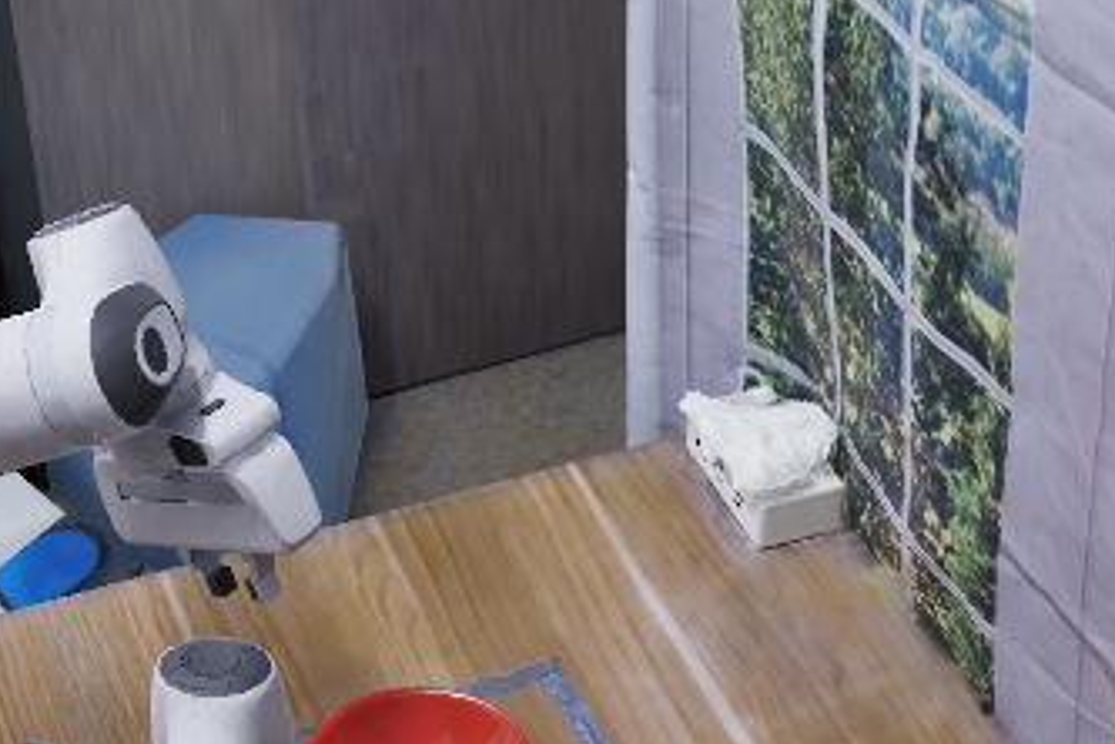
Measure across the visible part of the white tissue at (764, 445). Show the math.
True size ≈ 9.8 cm
Edges: (700, 441), (829, 450)
Size in the image = √((829 − 700)² + (450 − 441)²) = 129 px
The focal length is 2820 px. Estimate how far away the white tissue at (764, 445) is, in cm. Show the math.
Depth = focal length × true size / size in the image = 2820 × 9.8 / 129 = 214.2 cm
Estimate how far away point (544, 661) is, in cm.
211.8
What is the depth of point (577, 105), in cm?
355.2
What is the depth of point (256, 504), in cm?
186.9
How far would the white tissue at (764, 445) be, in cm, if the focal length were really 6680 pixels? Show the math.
Depth = focal length × true size / size in the image = 6680 × 9.8 / 129 = 507.5 cm
